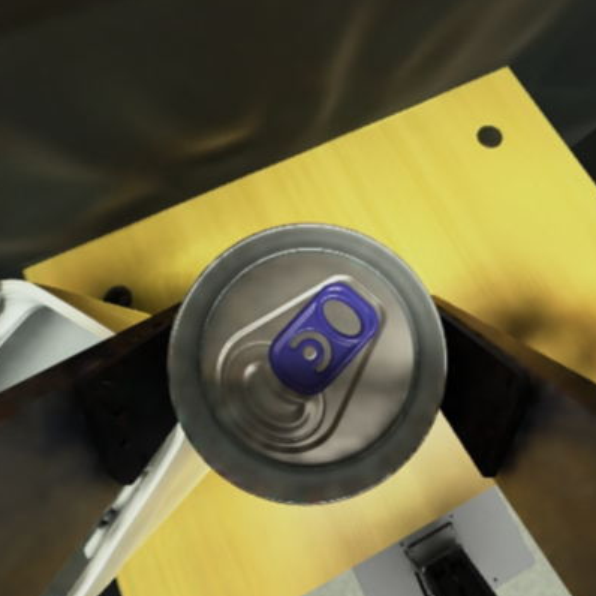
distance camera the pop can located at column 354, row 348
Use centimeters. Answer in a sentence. From the lens, the pop can located at column 354, row 348 is about 4.8 centimeters away.
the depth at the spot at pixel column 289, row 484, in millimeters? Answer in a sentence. Seen from the camera, the spot at pixel column 289, row 484 lies at a depth of 44 millimeters.
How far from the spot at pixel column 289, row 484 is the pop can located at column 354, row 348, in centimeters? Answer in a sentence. A string stretched from the pop can located at column 354, row 348 to the spot at pixel column 289, row 484 would measure 2.9 centimeters.
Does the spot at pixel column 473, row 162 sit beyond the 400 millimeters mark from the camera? yep
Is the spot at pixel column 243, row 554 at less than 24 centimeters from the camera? nope
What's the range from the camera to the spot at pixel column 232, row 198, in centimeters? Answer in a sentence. Along the camera's viewing axis, the spot at pixel column 232, row 198 is 58.5 centimeters out.
